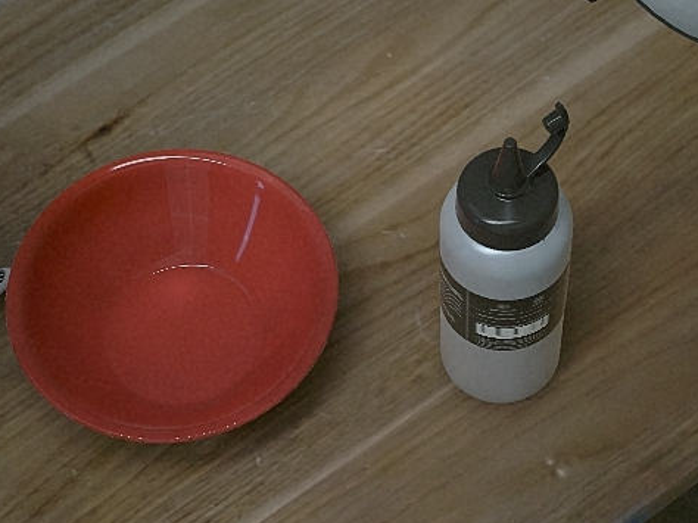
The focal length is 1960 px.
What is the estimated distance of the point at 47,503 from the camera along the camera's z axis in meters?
0.977

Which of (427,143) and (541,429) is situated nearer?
(541,429)

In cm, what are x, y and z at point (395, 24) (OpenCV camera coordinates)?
(2.6, -13.5, 111.3)

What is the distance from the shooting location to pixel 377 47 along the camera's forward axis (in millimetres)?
1106

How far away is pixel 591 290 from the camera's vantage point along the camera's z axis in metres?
1.022

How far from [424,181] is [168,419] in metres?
0.199

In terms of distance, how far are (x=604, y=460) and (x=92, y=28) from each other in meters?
0.389

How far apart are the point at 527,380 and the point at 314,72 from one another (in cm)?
23.6

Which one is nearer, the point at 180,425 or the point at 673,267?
the point at 180,425

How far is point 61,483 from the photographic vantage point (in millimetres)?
981

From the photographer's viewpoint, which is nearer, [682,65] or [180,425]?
[180,425]

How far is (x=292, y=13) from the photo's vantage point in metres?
1.120

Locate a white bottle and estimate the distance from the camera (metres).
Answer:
(479, 357), 0.948 metres

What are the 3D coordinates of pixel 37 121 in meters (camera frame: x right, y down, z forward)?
(-0.174, -0.078, 1.091)

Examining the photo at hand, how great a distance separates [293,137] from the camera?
42.44 inches

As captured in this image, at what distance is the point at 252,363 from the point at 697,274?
0.778 ft

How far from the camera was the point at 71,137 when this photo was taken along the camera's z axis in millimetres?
1085

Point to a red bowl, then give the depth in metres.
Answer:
(212, 338), 1.012 metres

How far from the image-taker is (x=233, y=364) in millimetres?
1002
